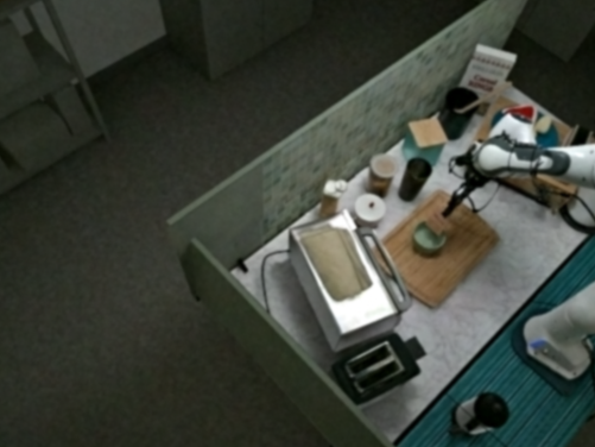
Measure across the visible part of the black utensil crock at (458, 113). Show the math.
Actual size ≈ 12.8 cm
Edges: (442, 104), (471, 121)
Apparent size = √((471 - 442)² + (121 - 104)²) = 34 px
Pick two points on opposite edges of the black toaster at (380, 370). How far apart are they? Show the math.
Actual size ≈ 15.4 cm
Edges: (365, 344), (393, 390)
Apparent size = √((393 - 365)² + (390 - 344)²) = 54 px
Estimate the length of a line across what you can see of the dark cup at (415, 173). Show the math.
Actual size ≈ 16.9 cm
Edges: (403, 200), (423, 159)
Apparent size = √((423 - 403)² + (200 - 159)²) = 46 px
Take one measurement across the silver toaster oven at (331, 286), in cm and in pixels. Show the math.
Actual size ≈ 40.4 cm
Edges: (306, 222), (354, 343)
Apparent size = √((354 - 306)² + (343 - 222)²) = 130 px
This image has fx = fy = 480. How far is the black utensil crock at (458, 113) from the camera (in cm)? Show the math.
Depth = focal length × actual size / apparent size = 480 × 12.8 / 34 = 180.7 cm
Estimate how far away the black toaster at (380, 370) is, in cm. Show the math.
Depth = focal length × actual size / apparent size = 480 × 15.4 / 54 = 136.9 cm
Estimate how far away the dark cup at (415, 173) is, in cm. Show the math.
Depth = focal length × actual size / apparent size = 480 × 16.9 / 46 = 176.3 cm
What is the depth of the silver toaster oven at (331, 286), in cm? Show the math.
Depth = focal length × actual size / apparent size = 480 × 40.4 / 130 = 149.2 cm
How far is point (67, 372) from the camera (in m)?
2.352
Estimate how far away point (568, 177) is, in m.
1.157
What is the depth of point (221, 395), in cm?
234.5
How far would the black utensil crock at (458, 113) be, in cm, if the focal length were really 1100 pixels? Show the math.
Depth = focal length × actual size / apparent size = 1100 × 12.8 / 34 = 414.1 cm
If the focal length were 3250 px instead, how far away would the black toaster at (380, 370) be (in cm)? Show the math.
Depth = focal length × actual size / apparent size = 3250 × 15.4 / 54 = 926.9 cm
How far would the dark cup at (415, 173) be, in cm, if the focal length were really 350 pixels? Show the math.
Depth = focal length × actual size / apparent size = 350 × 16.9 / 46 = 128.6 cm
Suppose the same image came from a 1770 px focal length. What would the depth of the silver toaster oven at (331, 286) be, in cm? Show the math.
Depth = focal length × actual size / apparent size = 1770 × 40.4 / 130 = 550.1 cm
